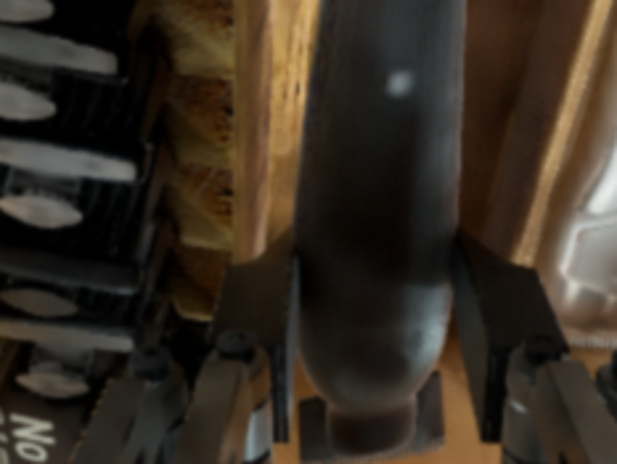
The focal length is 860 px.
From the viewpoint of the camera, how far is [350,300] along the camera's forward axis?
18.2 cm

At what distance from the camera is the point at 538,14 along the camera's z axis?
23.9cm

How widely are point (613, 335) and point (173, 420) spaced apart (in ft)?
0.581

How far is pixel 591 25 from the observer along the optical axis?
18.4cm

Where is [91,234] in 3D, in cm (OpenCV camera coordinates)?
(-6.0, 0.0, 24.3)

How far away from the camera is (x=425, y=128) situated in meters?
0.156

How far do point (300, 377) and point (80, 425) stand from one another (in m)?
0.068

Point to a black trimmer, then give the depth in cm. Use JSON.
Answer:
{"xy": [395, 205], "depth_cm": 16.6}

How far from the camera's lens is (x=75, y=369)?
0.865ft

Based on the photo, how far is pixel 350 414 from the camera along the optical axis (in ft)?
0.716

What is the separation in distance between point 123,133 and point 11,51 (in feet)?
0.115

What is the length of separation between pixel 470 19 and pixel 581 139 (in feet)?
0.163

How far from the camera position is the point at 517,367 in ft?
0.440

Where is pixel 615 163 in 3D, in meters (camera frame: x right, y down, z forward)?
(0.079, -0.018, 0.218)

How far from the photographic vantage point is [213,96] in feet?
0.808
